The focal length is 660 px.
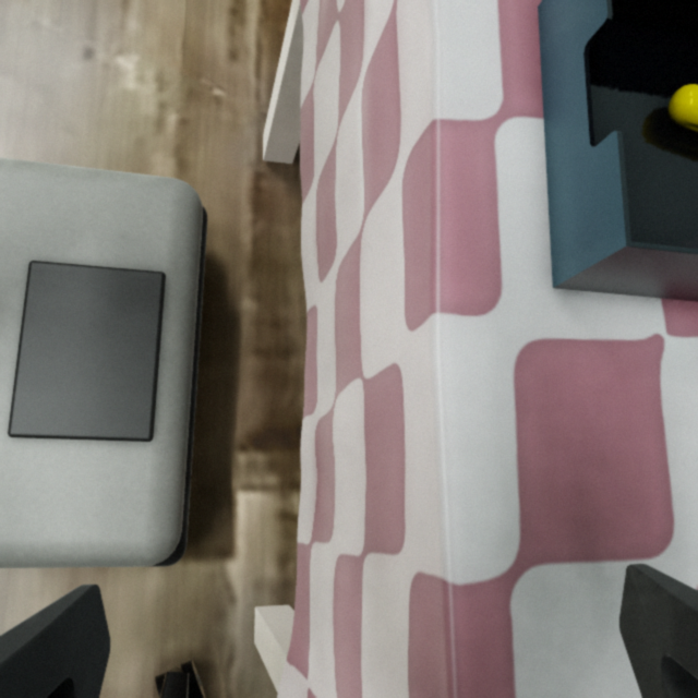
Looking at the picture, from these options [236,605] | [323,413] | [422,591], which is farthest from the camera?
[236,605]

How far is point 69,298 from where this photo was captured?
0.746 meters

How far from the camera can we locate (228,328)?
0.998 metres

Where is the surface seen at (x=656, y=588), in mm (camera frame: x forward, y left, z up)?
(101, -47, -37)

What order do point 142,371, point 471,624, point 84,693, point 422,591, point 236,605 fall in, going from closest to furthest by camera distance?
point 84,693 < point 471,624 < point 422,591 < point 142,371 < point 236,605

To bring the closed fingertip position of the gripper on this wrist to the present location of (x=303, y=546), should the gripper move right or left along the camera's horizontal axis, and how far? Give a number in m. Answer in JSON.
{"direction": "left", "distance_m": 0.035}

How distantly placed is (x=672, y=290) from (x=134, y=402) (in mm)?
610

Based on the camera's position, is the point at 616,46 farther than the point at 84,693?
Yes

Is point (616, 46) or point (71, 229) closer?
point (616, 46)

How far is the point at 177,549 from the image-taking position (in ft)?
2.651

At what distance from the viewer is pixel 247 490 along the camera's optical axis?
37.59 inches

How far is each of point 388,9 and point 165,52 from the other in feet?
2.799

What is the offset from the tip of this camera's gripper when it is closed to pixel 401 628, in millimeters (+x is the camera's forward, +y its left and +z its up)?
(154, -19, -70)

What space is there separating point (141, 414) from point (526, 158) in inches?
22.77

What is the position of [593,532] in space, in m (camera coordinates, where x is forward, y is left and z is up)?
(0.243, -0.090, -0.068)

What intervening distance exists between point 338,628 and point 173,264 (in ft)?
1.753

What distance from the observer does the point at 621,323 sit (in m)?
0.266

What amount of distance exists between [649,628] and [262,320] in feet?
3.054

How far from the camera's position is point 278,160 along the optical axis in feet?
3.504

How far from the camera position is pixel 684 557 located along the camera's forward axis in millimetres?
249

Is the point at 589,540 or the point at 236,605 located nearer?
the point at 589,540

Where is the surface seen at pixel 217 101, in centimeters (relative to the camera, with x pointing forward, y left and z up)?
(107.1, 21.3, 40.1)

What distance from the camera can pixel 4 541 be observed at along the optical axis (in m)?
0.688

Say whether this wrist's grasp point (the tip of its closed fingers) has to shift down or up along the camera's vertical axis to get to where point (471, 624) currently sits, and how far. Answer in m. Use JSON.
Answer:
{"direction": "down", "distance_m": 0.050}

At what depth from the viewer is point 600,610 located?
23.7 centimetres

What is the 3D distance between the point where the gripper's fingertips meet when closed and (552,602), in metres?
0.145

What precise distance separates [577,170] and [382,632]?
0.691 ft
